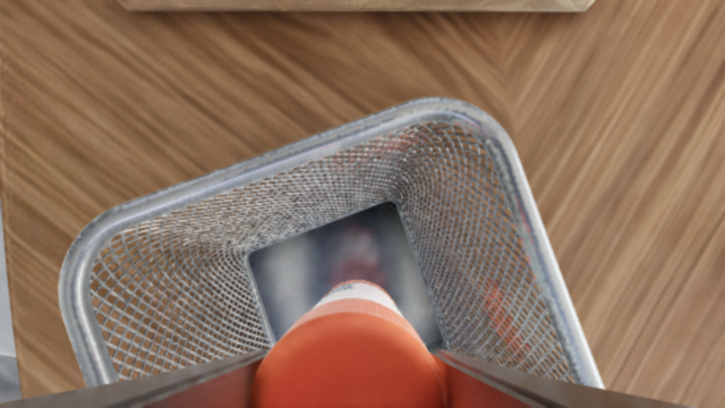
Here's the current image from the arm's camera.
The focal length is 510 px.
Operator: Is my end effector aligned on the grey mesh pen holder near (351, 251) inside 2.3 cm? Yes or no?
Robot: No
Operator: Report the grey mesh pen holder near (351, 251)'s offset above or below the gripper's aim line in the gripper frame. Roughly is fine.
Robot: Down by 0.05 m
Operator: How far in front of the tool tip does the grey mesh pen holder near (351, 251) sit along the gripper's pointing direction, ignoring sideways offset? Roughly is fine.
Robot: About 0.11 m
